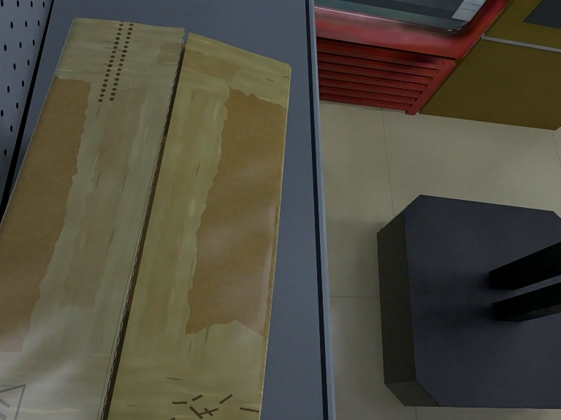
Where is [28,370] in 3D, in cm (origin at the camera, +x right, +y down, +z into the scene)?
(-11.8, 7.5, 22.1)

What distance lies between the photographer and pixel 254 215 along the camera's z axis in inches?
10.92

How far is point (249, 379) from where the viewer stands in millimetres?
243

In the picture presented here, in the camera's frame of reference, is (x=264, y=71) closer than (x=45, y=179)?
No

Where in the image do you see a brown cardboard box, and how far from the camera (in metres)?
[90, 244], 0.246 metres

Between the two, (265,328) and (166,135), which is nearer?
(265,328)

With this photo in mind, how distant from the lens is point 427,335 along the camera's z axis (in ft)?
4.066

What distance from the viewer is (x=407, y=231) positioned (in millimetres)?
1349

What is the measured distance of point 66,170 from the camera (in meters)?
0.262

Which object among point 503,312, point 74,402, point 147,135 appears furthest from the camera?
point 503,312

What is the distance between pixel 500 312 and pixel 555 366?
22.3cm

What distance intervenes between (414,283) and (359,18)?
796 mm

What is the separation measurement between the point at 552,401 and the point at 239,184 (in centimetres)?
134.6

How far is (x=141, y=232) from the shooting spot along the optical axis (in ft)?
0.821

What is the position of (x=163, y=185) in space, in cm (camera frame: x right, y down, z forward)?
(-6.7, -1.4, 26.5)

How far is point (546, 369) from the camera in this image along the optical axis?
1.271m

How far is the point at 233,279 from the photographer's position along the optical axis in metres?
0.259

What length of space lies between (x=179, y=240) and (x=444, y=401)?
1.148 m
